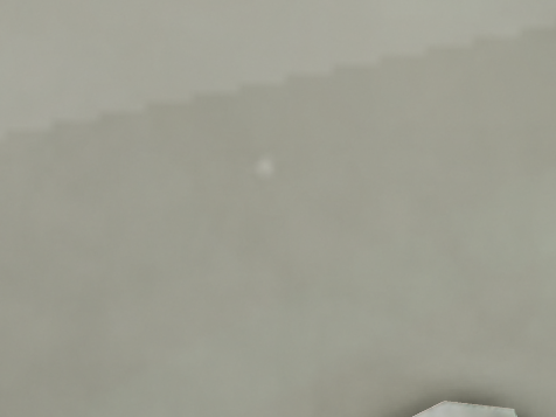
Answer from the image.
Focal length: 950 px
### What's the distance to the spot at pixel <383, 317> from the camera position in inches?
5.7 inches.

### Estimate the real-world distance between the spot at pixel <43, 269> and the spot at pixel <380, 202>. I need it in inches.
2.1 inches.

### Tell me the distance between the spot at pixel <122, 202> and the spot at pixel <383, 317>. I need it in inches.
1.8 inches.

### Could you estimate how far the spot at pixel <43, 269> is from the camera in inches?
6.0 inches.

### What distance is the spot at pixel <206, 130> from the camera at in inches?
6.1 inches.

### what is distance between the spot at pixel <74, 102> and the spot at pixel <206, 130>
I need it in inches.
0.9 inches.

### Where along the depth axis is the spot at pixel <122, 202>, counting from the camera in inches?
6.1 inches.

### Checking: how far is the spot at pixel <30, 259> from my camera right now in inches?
6.1 inches.

